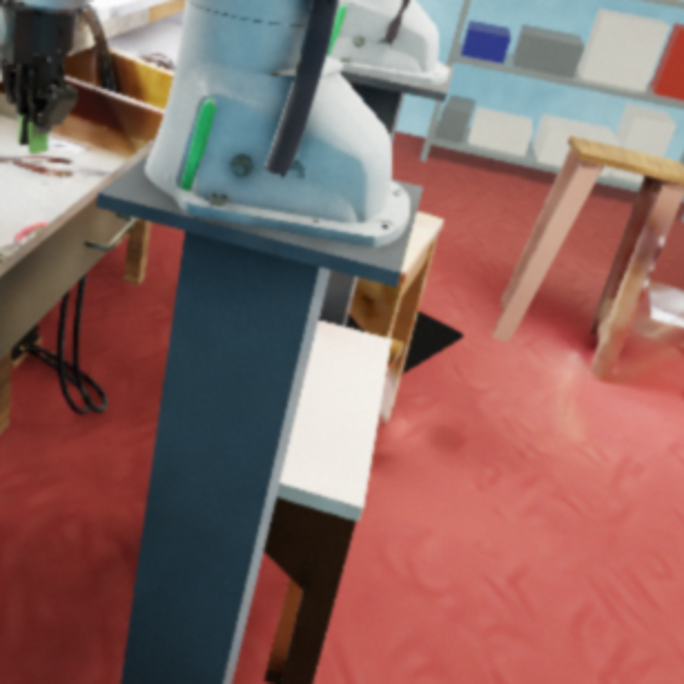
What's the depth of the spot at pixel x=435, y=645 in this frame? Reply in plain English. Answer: The z-distance from the camera to the spot at pixel x=435, y=645 is 1.54 m.
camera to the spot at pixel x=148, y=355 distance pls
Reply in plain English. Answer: Looking through the camera, the spot at pixel x=148, y=355 is about 2.09 m away.
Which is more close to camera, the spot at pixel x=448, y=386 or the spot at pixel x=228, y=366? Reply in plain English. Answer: Of the two, the spot at pixel x=448, y=386 and the spot at pixel x=228, y=366, the one nearest the camera is the spot at pixel x=228, y=366.
